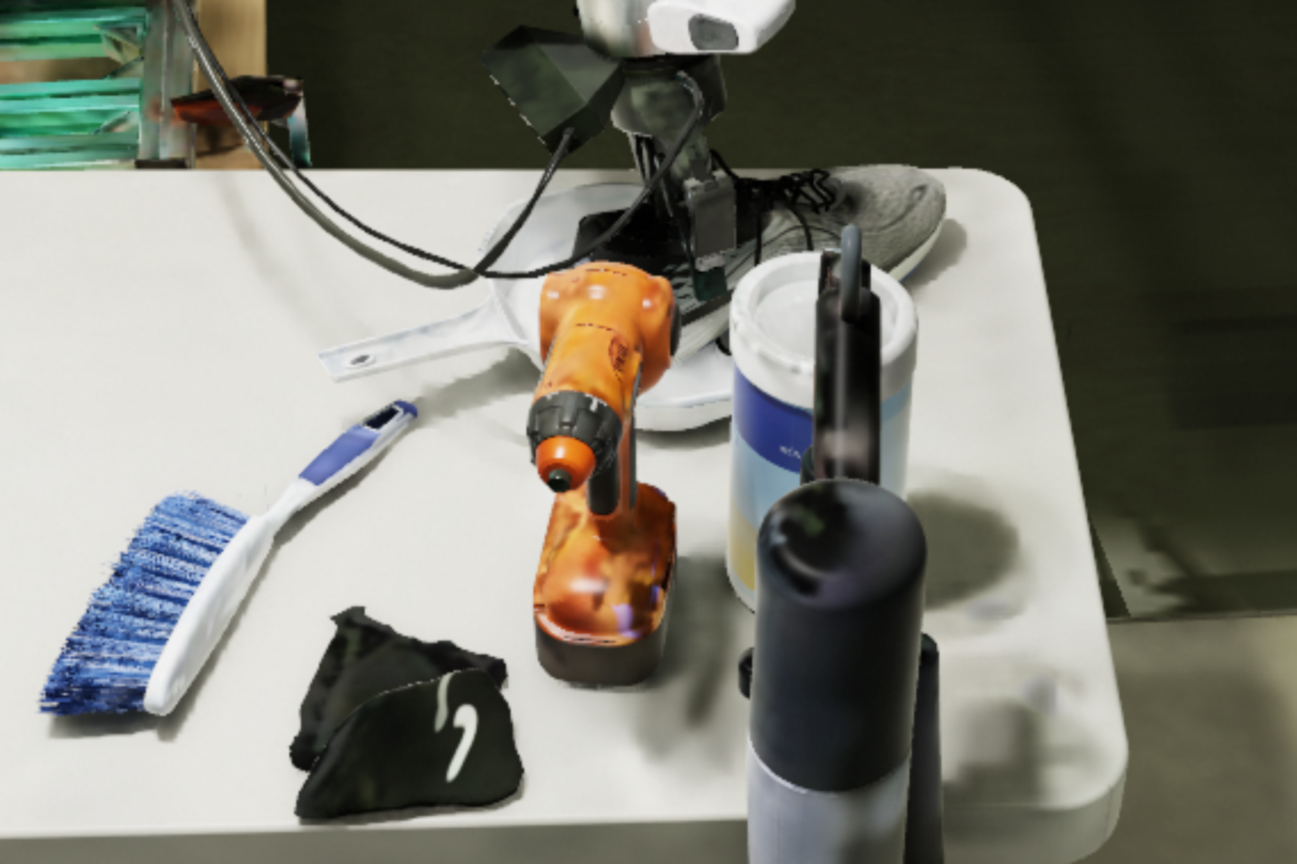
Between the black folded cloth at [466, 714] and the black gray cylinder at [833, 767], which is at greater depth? the black folded cloth
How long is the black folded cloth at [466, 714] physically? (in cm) 11 centimetres
